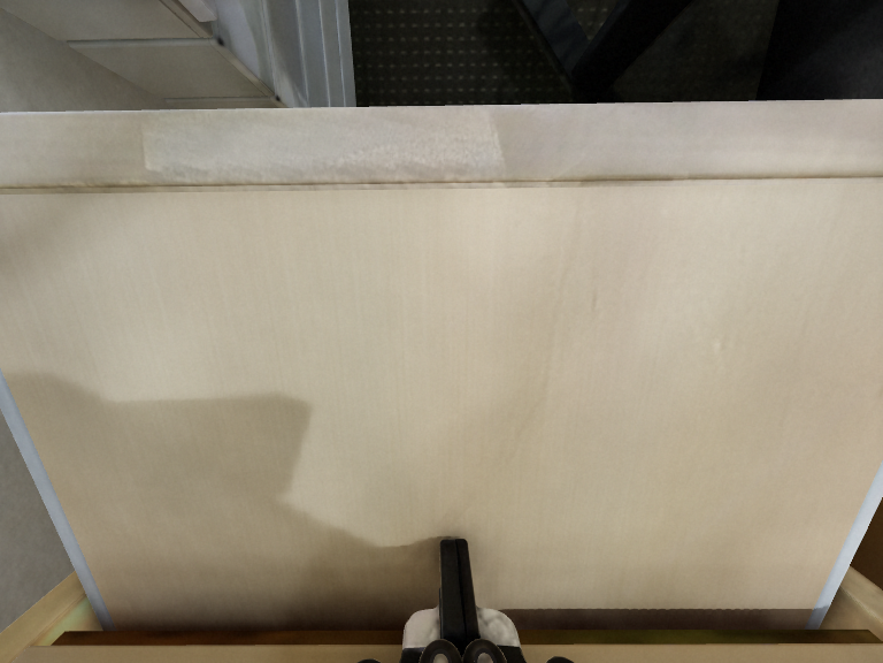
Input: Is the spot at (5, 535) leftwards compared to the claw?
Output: yes
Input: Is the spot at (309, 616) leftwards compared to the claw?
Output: yes
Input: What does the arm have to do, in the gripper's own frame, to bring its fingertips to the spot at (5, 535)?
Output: left: 290 mm, down: 37 mm, forward: 58 mm
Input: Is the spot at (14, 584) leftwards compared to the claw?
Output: yes
